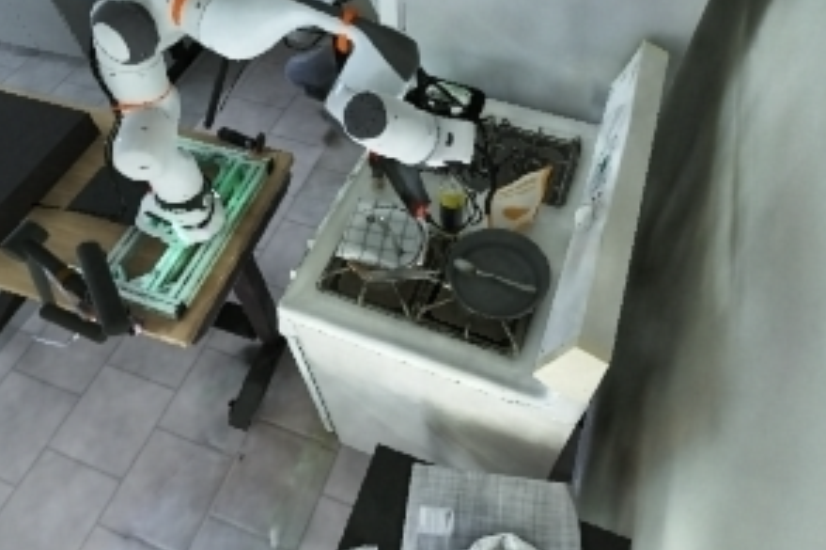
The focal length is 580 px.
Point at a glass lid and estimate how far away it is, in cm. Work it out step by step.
Position in the image: (390, 238)
Endpoints: (355, 238), (425, 238)
Size in the image = 425 - 355 = 70 px
True size ≈ 14.7 cm
Depth = focal length · true size / size in the image = 580 · 14.7 / 70 = 121.8 cm
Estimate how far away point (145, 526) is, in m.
1.757
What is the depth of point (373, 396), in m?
1.370
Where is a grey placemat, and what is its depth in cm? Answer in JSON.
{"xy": [472, 506], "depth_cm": 109.7}
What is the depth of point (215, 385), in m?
2.023
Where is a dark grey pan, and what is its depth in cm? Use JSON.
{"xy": [491, 291], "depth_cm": 115.4}
